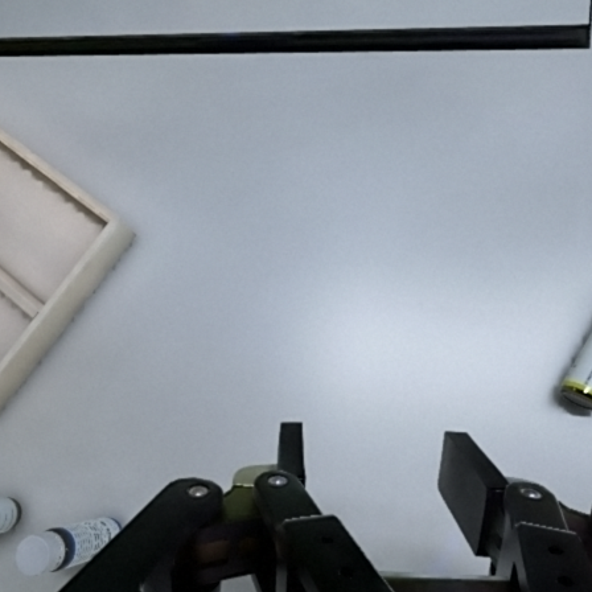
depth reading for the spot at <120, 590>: 78mm
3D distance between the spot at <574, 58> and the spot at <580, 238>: 132mm
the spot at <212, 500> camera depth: 106mm
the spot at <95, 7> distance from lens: 472mm
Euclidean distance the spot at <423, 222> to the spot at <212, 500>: 288mm
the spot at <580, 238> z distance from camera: 334mm
